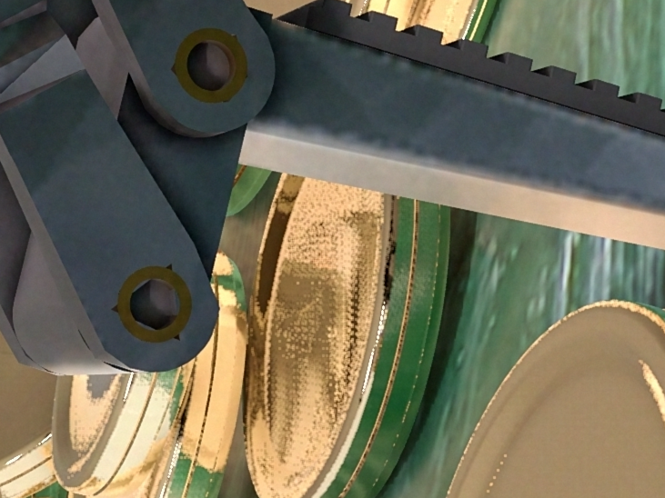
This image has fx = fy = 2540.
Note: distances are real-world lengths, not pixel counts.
Please compute the straight-line distance between the spot at pixel (115, 298) and the spot at pixel (644, 495). -> About 91mm
I'd like the distance from the camera to the spot at pixel (197, 231). -> About 204mm
Tell me if the spot at pixel (22, 110) is beyond 480mm from the camera. Answer yes or no. -> No
How far into the scene is the spot at pixel (115, 298), counting from the camera? -> About 196mm
If you measured from the camera, would the spot at pixel (14, 63) or the spot at pixel (644, 495) be closer? -> The spot at pixel (14, 63)
Give me the range from the camera to the spot at pixel (138, 202). -> About 197mm
is the camera less than 300mm away from the spot at pixel (265, 400)
Answer yes or no. -> No
